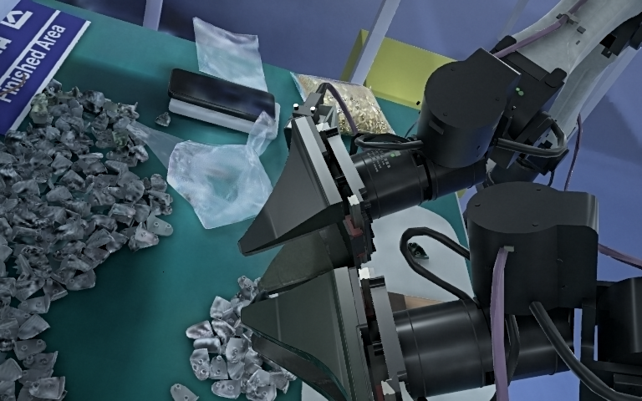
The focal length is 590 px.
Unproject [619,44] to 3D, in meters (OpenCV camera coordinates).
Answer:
(0.326, -0.170, 0.646)

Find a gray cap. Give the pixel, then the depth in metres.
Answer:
[78,283], 0.585 metres

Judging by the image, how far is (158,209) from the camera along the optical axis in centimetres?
68.6

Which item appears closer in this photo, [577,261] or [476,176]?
[577,261]

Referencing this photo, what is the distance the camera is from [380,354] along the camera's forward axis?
1.208ft

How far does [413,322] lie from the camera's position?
375 mm

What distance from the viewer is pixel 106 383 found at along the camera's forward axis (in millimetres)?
526

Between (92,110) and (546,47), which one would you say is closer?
(546,47)

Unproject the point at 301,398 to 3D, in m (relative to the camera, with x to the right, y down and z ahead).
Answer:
(-0.019, 0.193, 0.579)

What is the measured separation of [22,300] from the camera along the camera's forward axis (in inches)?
21.76

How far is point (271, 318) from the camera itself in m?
0.401

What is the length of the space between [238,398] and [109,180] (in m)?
0.303

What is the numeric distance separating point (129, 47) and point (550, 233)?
0.765 meters

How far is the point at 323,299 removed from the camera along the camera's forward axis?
388 mm

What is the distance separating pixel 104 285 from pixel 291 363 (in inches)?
10.59

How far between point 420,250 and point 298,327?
430mm

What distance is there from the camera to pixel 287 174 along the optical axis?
454 millimetres

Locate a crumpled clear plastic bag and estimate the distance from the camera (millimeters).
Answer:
[200,176], 737 millimeters

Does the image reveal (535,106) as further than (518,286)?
Yes

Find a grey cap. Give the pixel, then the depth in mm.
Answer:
[252,383], 553 mm
